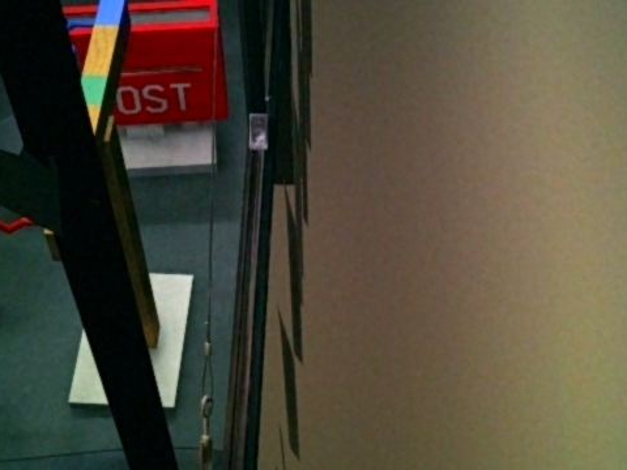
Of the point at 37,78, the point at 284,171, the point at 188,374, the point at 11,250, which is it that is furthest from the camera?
the point at 284,171

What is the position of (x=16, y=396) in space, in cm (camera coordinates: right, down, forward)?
(-28.4, 15.4, 114.3)

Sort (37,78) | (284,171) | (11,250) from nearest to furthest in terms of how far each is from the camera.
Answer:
(37,78) → (11,250) → (284,171)

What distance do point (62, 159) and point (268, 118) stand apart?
0.924 m

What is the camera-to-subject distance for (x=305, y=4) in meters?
1.790

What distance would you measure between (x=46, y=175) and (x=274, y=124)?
92.3 cm

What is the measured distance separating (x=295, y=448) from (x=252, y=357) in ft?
1.601

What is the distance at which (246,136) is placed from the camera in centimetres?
133.3

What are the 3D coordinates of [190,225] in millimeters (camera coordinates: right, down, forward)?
(-130, -10, 1261)

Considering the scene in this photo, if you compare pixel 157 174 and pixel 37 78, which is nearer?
pixel 37 78

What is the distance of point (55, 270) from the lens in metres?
1.228

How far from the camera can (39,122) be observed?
16.36 inches

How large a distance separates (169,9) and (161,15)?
15mm

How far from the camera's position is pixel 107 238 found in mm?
467

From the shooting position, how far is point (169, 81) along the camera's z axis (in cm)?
123.4

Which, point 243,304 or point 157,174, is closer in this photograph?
point 243,304

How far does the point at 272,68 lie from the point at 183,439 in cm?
48.3

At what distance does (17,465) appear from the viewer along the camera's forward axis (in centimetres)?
110.1

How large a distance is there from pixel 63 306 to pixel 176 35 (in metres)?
0.293

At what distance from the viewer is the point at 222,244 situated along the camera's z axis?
4.085 feet

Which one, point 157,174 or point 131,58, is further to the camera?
point 157,174

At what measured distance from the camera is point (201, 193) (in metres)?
1.285

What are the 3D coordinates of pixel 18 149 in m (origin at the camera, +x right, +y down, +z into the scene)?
(-0.103, -0.030, 0.419)
